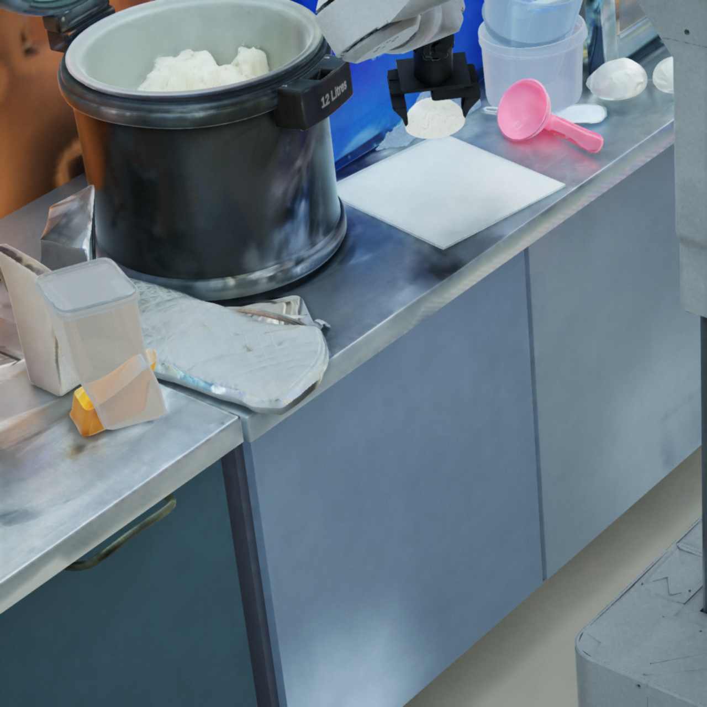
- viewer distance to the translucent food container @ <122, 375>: 2.77 m
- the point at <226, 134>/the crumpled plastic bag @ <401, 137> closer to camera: the point at <226, 134>
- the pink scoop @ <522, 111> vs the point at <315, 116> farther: the pink scoop @ <522, 111>
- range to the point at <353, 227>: 3.24 m
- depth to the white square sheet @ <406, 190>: 3.31 m
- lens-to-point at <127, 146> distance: 2.97 m
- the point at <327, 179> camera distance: 3.10 m
